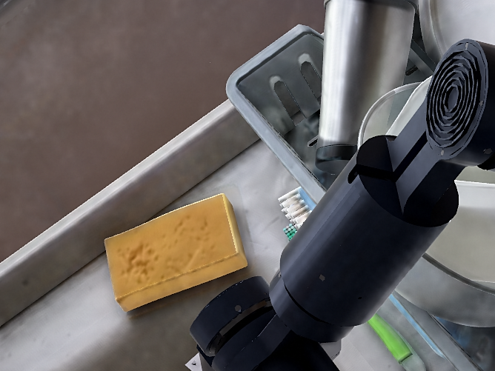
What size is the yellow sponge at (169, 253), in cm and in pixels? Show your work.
Physical span ~ 11.5 cm
Edge pixels: (110, 275), (238, 228)
Apparent span = sqrt((238 - 110)**2 + (275 - 228)**2) = 136 px
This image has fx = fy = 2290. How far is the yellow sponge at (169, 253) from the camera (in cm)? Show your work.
Depth = focal length * physical span / apparent span = 2290 * 11.5 / 136 = 193.6 cm
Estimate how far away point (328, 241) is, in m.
1.419
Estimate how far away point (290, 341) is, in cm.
150.4
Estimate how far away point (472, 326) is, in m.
1.813
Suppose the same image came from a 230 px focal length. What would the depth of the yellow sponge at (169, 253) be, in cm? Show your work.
Depth = focal length * physical span / apparent span = 230 * 11.5 / 136 = 19.4 cm
